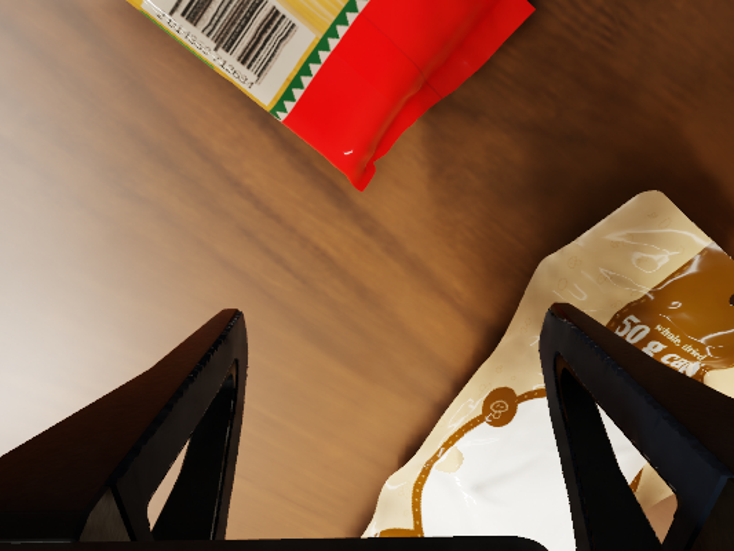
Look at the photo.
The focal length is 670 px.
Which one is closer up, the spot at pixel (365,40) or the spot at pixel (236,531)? the spot at pixel (365,40)
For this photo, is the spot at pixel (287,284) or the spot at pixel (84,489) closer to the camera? the spot at pixel (84,489)
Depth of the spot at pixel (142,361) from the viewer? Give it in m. 0.273 m
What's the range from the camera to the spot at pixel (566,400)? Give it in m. 0.137 m
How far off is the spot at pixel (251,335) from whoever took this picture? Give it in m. 0.278 m
